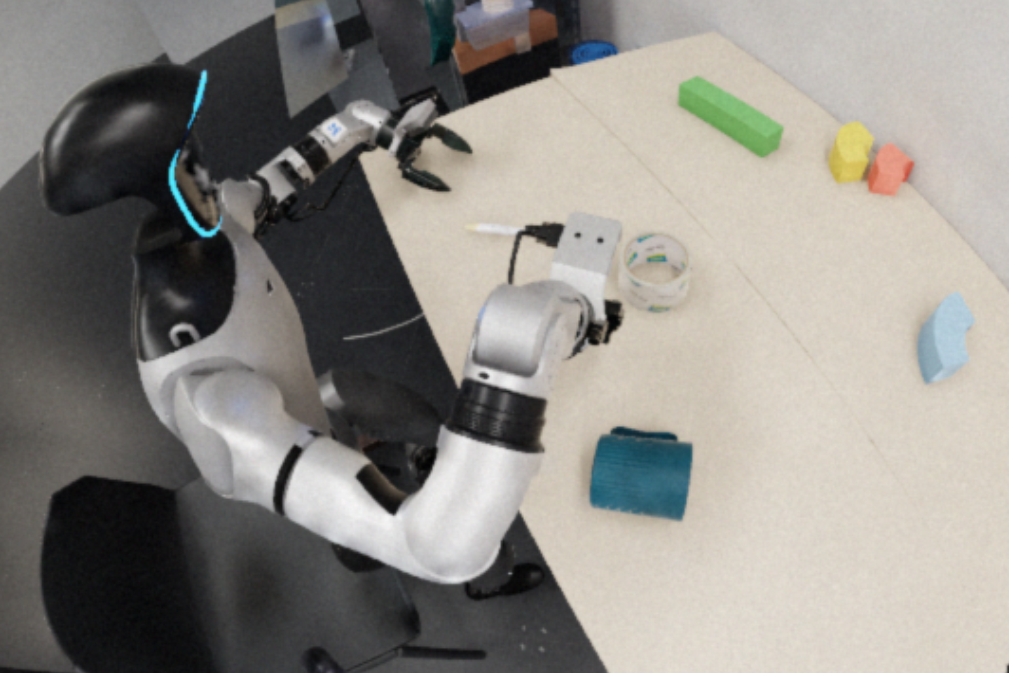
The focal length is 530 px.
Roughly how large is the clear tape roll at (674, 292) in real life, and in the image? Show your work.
True span ≈ 10.4 cm
Opposite edges: (655, 231), (655, 312)
Apparent span = 312 − 231 = 81 px
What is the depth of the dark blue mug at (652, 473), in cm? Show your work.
True span ≈ 9.3 cm
Opposite edges: (592, 465), (690, 479)
Apparent span = √((690 − 592)² + (479 − 465)²) = 99 px
Depth = focal length × true span ÷ apparent span = 530 × 9.3 ÷ 99 = 49.8 cm
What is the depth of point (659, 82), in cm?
87.1
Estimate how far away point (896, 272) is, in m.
0.661
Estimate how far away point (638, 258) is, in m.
0.671
